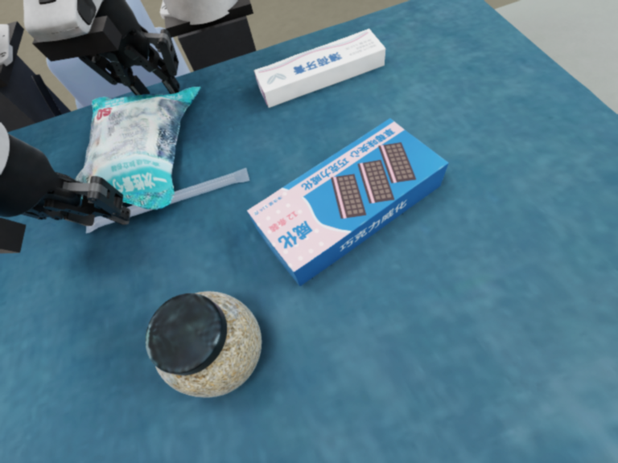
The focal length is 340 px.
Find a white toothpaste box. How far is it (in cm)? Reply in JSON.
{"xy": [360, 51], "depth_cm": 51.7}
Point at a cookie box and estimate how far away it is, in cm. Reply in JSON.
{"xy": [313, 215], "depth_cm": 37.0}
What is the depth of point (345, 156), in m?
0.404
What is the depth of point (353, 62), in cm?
51.2
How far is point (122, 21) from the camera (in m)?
0.429
